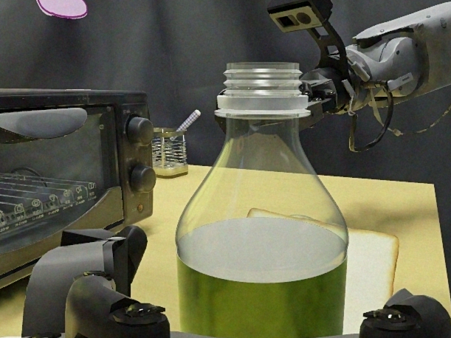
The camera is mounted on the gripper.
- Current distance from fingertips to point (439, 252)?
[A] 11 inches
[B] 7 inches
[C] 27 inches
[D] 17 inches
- [D]
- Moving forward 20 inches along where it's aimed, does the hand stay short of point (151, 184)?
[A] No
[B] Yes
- [A]
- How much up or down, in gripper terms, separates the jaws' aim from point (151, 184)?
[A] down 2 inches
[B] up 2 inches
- [B]
